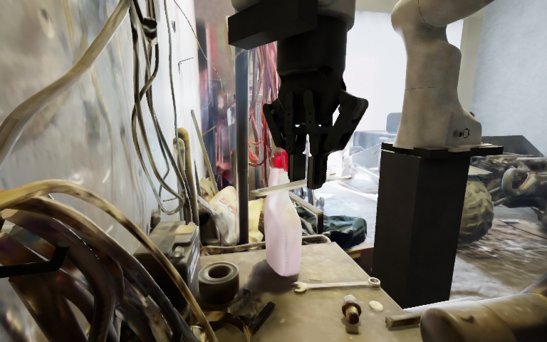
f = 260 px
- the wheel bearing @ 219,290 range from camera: 38.2 cm
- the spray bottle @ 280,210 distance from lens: 45.6 cm
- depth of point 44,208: 13.0 cm
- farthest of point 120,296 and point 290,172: point 290,172
